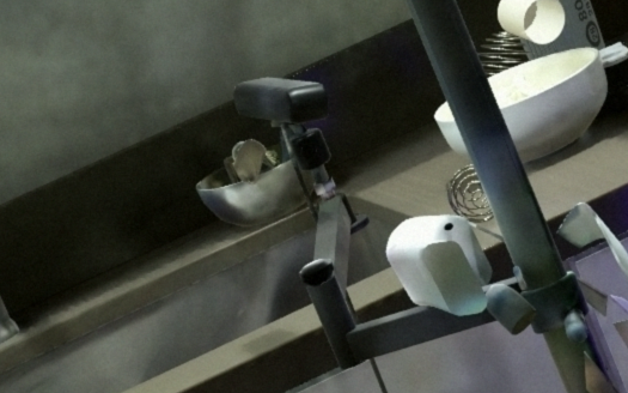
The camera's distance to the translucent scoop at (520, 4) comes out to 4.01 m.
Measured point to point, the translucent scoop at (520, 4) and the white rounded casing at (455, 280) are 0.83 m apart.
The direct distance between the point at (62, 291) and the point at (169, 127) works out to 0.20 m.
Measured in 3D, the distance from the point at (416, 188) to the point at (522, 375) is 0.37 m.
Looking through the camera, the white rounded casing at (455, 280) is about 3.21 m away.
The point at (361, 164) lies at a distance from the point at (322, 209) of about 0.69 m.
